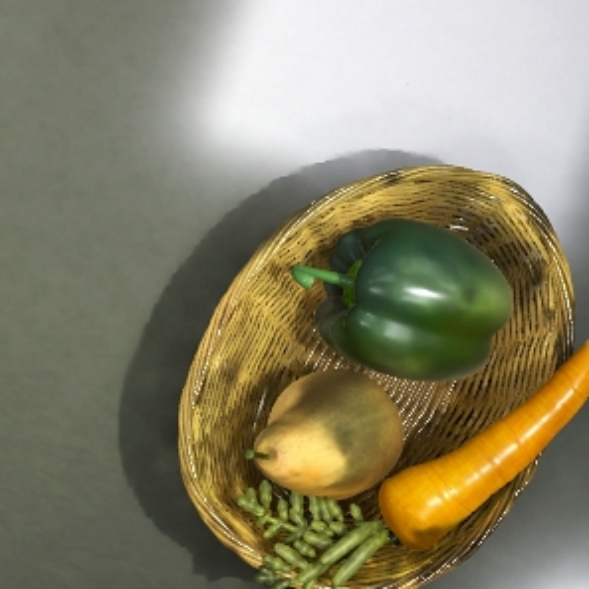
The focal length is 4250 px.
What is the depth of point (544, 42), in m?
2.189
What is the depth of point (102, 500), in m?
2.149
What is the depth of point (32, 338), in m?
2.155
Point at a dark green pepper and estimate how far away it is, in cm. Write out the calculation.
Position in the image: (401, 274)
Edges: (329, 260), (491, 341)
Size in pixels = sqrt((491 - 329)**2 + (341 - 260)**2) = 181 px
Real size ~ 9.1 cm
Distance = focal length * real size / size in pixels = 4250 * 9.1 / 181 = 213.7 cm
